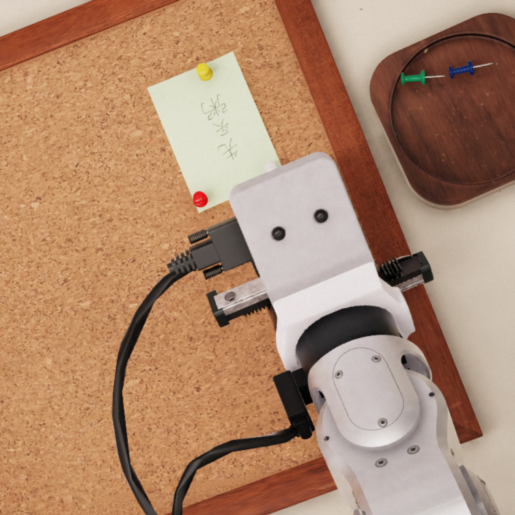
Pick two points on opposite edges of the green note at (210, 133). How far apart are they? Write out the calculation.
Real size ≈ 5.1 cm
Edges: (172, 150), (259, 113)
Size in the image = sqrt((259 - 172)^2 + (150 - 113)^2) = 95 px
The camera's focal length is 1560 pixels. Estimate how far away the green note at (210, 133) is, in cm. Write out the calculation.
Distance = focal length * real size / size in the image = 1560 * 5.1 / 95 = 83.7 cm
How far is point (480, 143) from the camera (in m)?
0.83
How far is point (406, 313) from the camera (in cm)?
71.9
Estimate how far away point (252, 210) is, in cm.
68.0
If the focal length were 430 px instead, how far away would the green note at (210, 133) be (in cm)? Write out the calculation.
Distance = focal length * real size / size in the image = 430 * 5.1 / 95 = 23.1 cm
